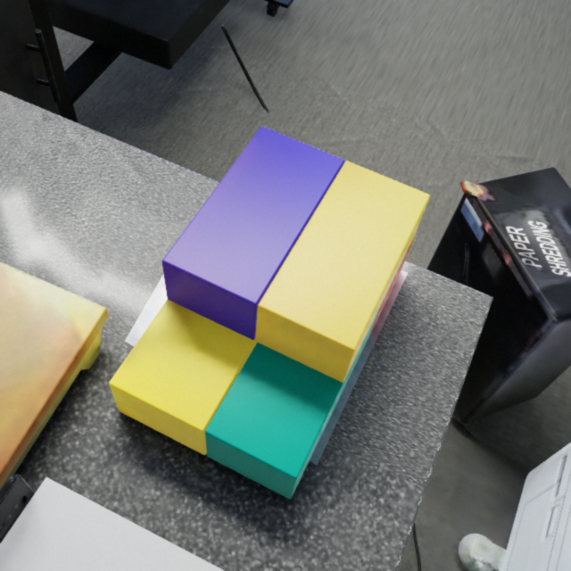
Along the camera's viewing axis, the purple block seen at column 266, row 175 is 0.6 meters out.
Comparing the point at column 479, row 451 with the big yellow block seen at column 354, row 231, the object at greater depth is the point at column 479, row 451.
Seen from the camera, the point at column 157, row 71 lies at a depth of 2.2 meters.
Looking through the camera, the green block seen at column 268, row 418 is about 0.6 meters away.
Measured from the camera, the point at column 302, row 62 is 2.2 meters away.
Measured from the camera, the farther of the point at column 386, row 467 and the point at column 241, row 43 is the point at column 241, row 43.
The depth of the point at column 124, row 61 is 2.2 meters.
